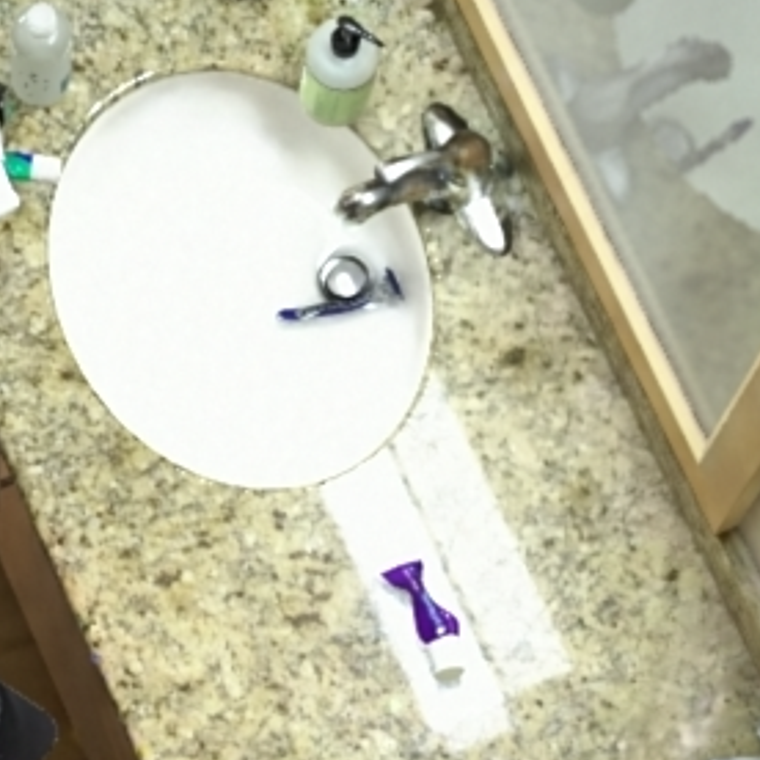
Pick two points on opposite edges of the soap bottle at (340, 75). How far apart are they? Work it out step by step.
Real size ≈ 6.8 cm
Endpoints: (303, 66), (373, 84)
Apparent size = √((373 − 303)² + (84 − 66)²) = 72 px
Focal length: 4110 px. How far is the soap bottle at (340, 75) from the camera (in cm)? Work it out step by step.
Distance from the camera = focal length × real size / apparent size = 4110 × 6.8 / 72 = 388.2 cm
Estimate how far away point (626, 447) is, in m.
3.810
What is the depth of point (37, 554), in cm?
419.0
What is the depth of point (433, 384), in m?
3.828
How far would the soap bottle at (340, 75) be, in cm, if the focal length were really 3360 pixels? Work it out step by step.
Distance from the camera = focal length × real size / apparent size = 3360 × 6.8 / 72 = 317.3 cm
